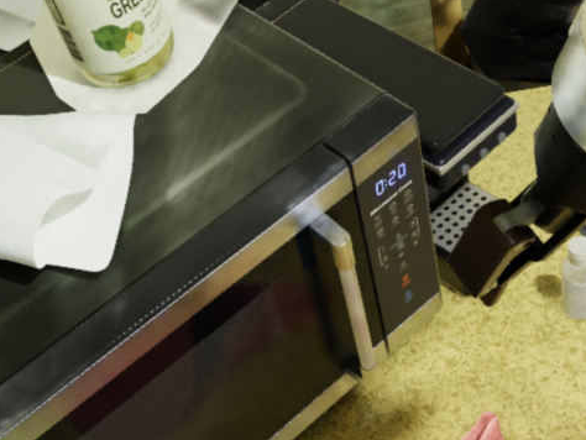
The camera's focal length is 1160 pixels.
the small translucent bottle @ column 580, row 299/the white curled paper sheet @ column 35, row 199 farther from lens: the small translucent bottle
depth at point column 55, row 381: 82.8 centimeters
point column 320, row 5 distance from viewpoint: 119.2 centimeters
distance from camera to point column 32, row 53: 108.4 centimeters
